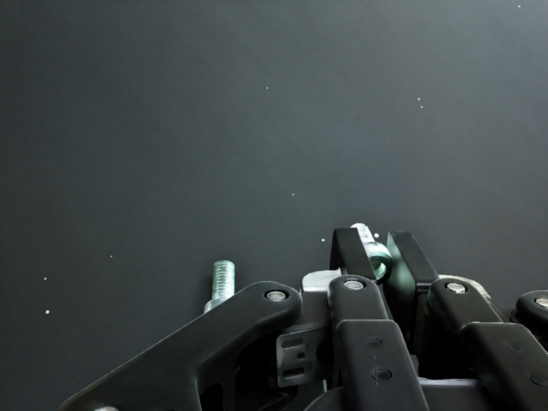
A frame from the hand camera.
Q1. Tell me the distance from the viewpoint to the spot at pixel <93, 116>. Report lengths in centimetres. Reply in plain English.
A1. 22.8 centimetres from the camera.

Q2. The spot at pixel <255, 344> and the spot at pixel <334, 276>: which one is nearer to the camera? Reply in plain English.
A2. The spot at pixel <255, 344> is nearer.

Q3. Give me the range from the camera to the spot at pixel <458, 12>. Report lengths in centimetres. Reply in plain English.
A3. About 26.7 centimetres.

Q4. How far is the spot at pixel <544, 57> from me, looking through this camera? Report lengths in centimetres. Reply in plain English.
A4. Roughly 25.1 centimetres from the viewpoint.

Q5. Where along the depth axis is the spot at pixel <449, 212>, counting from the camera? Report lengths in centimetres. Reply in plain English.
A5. The depth is 20.5 centimetres.

